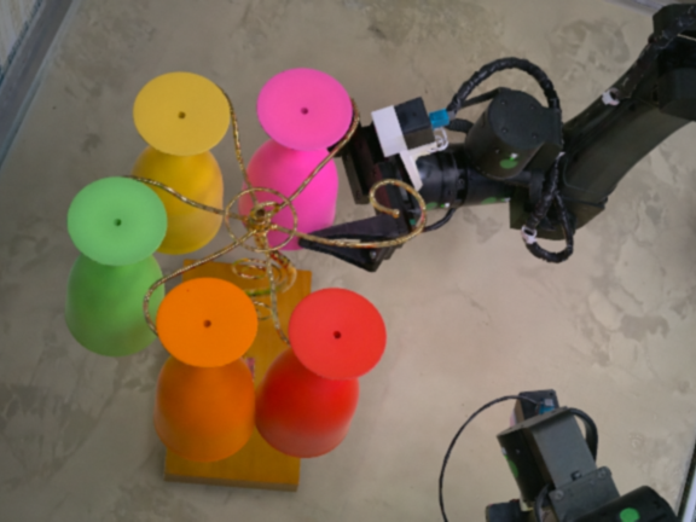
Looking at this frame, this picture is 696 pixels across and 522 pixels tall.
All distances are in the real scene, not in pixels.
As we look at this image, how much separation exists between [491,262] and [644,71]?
0.372 m

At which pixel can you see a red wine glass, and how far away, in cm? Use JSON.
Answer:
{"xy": [343, 336], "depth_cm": 160.2}

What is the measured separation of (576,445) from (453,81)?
651 mm

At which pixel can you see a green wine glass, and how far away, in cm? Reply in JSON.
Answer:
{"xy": [128, 218], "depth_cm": 161.5}

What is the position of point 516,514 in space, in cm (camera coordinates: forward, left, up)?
(164.9, -13.2, -19.8)

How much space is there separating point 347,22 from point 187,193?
462 millimetres

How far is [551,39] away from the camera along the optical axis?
214.2 centimetres

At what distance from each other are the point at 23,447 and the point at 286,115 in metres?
0.427

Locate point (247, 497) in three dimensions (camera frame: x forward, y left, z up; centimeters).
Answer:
(188.4, 9.0, -21.0)

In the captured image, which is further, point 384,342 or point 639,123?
point 639,123

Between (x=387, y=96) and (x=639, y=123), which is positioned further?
(x=387, y=96)

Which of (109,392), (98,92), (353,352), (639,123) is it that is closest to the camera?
(353,352)

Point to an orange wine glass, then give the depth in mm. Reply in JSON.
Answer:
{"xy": [191, 381], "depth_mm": 1635}

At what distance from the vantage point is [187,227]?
5.735ft

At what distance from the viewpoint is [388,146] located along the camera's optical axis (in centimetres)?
173.6

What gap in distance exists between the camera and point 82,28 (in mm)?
2080

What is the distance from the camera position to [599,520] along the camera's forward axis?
1483 mm

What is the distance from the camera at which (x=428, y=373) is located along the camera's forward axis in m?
1.958

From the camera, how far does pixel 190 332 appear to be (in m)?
1.578

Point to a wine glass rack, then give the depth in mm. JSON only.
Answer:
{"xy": [280, 286], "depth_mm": 1747}

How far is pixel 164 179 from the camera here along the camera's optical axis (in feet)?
5.615
